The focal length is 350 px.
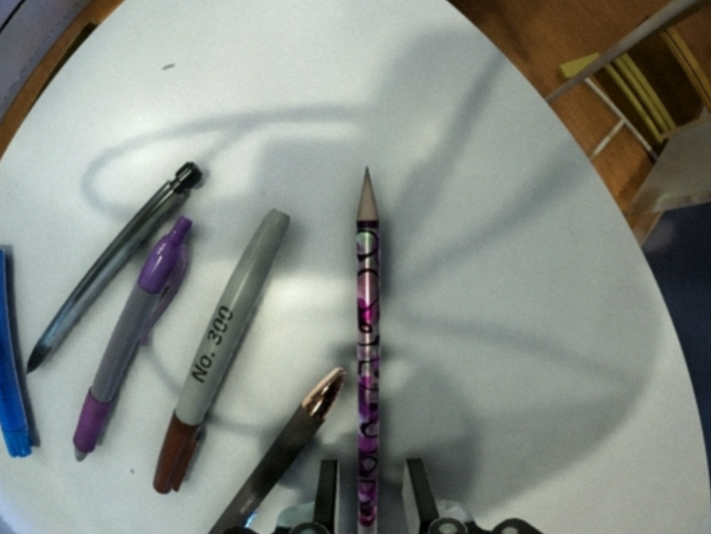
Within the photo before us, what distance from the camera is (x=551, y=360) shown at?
12.4 cm

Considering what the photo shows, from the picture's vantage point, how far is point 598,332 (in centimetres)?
12.4

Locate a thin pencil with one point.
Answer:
[365, 351]

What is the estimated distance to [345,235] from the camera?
0.119 meters

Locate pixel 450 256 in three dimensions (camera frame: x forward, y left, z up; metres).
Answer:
(0.120, -0.034, 0.004)

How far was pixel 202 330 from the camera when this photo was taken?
0.120 m

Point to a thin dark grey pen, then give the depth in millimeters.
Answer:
[145, 217], 108 millimeters

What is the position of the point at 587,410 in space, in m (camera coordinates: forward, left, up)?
(0.127, -0.109, -0.067)

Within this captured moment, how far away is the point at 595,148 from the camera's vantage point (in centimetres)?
82.9

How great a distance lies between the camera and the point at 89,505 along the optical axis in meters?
0.128

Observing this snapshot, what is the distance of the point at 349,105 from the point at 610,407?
180mm

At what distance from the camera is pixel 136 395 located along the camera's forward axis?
122 mm

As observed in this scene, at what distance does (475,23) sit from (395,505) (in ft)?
3.686

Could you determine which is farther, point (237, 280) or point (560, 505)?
point (560, 505)

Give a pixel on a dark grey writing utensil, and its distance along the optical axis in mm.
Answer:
(323,393), 113 mm

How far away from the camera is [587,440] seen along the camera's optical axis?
12.8 centimetres

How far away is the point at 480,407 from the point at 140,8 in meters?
0.234

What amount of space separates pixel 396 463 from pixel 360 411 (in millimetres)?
34

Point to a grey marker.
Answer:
(234,314)
